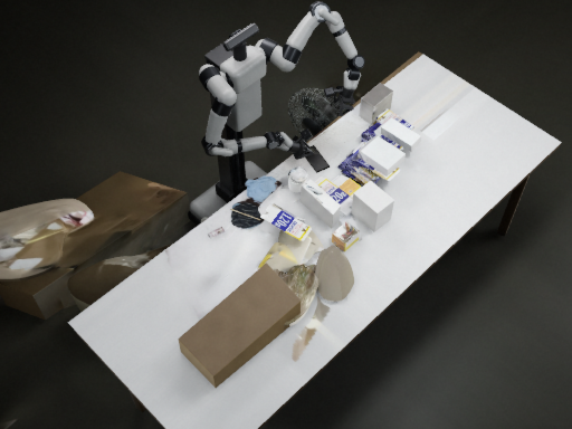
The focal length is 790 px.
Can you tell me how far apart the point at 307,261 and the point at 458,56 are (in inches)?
97.29

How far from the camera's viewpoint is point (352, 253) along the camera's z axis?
3.50m

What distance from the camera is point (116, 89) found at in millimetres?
5137

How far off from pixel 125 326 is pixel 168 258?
366 mm

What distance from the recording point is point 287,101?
507.3cm

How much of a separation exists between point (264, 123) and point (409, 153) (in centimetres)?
137.9

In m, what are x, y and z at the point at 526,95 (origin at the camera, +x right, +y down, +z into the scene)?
(1.552, -0.767, 5.093)

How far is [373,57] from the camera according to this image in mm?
5301

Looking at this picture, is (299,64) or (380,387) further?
(299,64)

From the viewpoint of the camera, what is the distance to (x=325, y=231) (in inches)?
140.44

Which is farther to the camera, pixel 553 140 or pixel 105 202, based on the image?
pixel 105 202

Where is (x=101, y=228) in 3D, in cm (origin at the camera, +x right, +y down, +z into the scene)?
(-98.0, 7.4, 418.8)

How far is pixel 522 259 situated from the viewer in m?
4.37

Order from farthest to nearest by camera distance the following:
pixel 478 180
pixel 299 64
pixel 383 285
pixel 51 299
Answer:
pixel 299 64 → pixel 51 299 → pixel 478 180 → pixel 383 285

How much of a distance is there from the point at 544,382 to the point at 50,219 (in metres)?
2.67

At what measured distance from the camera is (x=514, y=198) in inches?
164.72

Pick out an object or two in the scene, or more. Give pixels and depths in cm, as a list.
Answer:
- grey block (373, 103): 384.4 cm
- light blue rag (257, 189): 368.9 cm
- brown cardboard box (247, 326): 315.6 cm
- white block (388, 129): 372.0 cm

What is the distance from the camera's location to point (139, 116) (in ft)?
16.41
